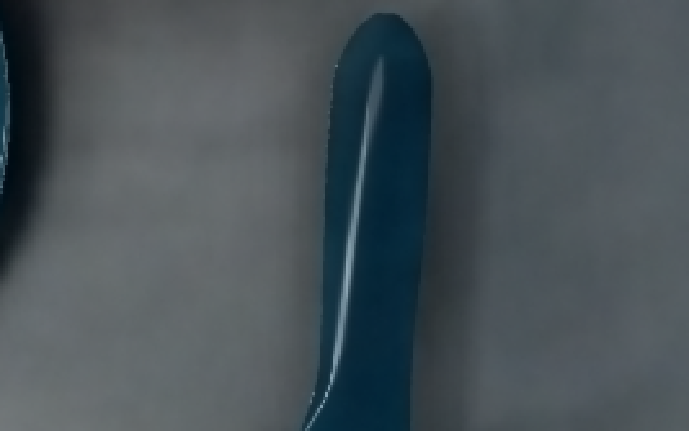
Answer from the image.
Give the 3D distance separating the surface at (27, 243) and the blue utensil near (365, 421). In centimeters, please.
5.9 centimeters

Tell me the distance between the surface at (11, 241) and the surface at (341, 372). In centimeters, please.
5.7 centimeters

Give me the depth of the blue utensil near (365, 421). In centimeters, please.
14.7 centimeters

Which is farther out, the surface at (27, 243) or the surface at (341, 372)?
the surface at (27, 243)

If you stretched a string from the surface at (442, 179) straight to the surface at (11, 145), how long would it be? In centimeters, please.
6.3 centimeters

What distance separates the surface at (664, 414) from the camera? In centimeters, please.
16.9 centimeters

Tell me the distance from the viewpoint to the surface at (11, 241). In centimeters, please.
17.0 centimeters

